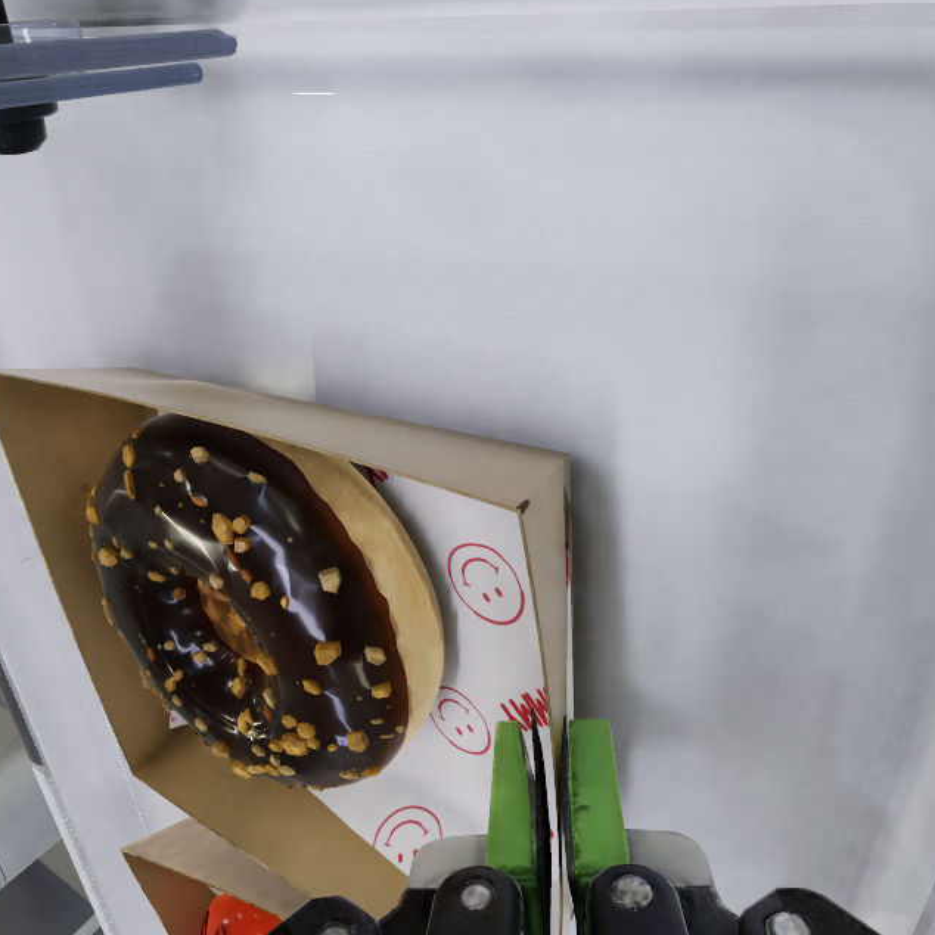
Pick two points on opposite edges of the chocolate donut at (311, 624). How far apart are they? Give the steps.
True size ≈ 8.5 cm
Opposite edges: (118, 446), (411, 740)
Size in the image = √((411 - 118)² + (740 - 446)²) = 415 px
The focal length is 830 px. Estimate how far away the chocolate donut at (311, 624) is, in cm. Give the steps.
Distance = focal length × true size / size in the image = 830 × 8.5 / 415 = 17.0 cm
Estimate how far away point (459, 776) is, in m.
0.205
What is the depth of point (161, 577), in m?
0.183
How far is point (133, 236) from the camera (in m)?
0.188
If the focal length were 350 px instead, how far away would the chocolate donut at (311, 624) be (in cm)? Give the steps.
Distance = focal length × true size / size in the image = 350 × 8.5 / 415 = 7.2 cm
